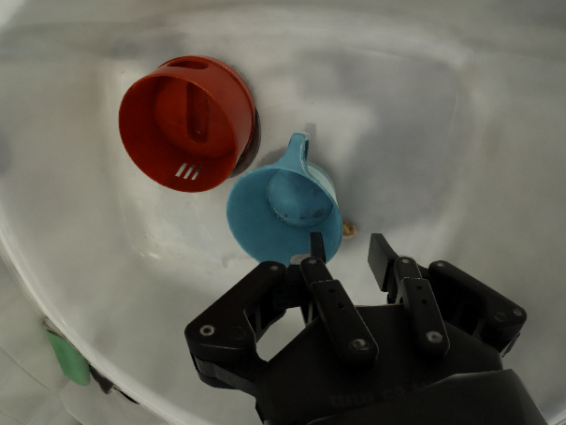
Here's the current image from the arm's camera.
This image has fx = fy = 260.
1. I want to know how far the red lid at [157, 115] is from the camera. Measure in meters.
Around 0.244 meters.
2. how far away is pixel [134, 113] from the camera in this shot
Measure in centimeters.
Its depth is about 20.9 centimeters.
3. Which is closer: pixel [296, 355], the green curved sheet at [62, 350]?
Pixel [296, 355] is in front.
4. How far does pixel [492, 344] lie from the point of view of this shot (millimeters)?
65 millimeters, roughly.
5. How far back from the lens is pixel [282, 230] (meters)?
About 0.257 meters from the camera.
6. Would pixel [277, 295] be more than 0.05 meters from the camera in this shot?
yes
